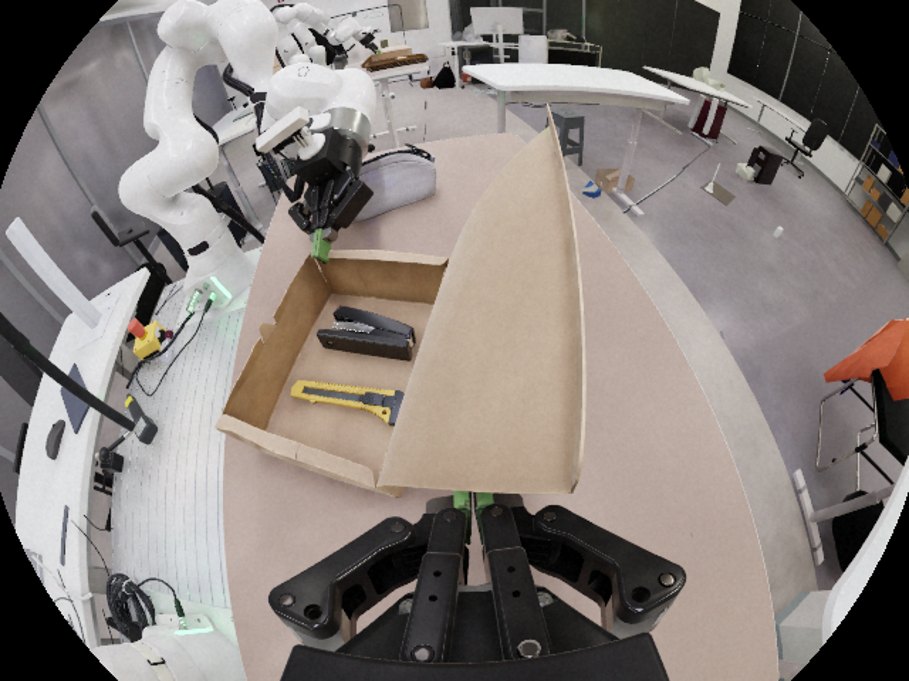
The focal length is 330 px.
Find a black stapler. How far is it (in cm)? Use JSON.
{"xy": [368, 338], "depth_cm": 36.1}
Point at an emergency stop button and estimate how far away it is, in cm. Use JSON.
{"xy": [148, 338], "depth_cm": 55.1}
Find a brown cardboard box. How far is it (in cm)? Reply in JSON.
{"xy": [490, 294], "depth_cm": 17.0}
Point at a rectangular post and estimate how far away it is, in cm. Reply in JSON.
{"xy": [98, 315], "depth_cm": 54.8}
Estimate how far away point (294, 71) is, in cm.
32.2
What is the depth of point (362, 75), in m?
0.40
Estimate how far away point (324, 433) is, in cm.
33.5
